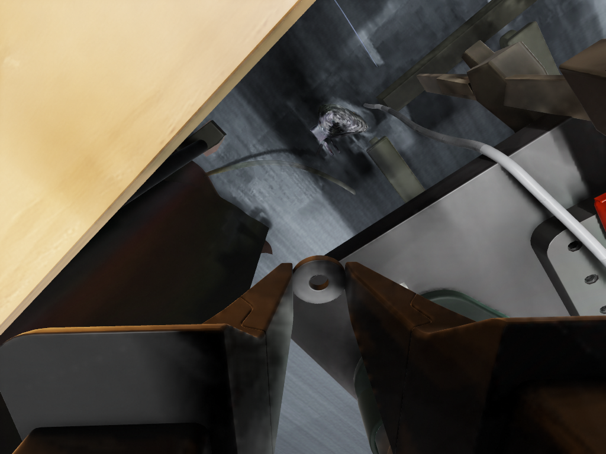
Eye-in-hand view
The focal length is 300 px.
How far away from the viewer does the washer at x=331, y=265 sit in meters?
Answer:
0.106 m
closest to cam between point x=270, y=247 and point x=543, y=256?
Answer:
point x=543, y=256
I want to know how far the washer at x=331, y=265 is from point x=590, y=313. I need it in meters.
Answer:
0.165 m
